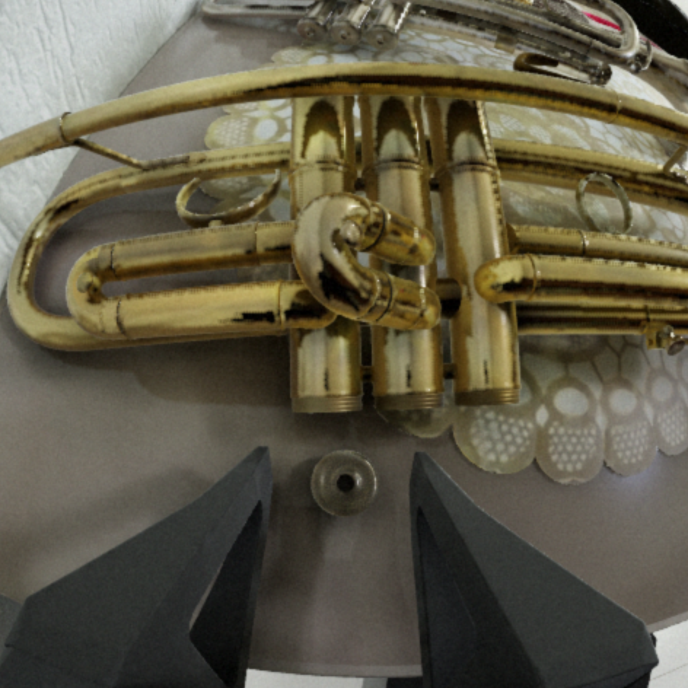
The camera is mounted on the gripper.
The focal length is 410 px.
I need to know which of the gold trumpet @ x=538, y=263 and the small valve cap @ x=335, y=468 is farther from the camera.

the small valve cap

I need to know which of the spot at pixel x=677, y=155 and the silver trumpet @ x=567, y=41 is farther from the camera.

the silver trumpet @ x=567, y=41

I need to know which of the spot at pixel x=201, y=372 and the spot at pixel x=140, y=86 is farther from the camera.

the spot at pixel x=140, y=86

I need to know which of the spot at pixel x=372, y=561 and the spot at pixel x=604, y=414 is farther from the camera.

the spot at pixel x=604, y=414

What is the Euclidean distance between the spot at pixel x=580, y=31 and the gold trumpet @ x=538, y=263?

302 mm or so.

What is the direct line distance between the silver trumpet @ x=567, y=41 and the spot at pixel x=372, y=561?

Around 317 mm, point to point.

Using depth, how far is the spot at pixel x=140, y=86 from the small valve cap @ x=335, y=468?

The distance is about 264 mm.

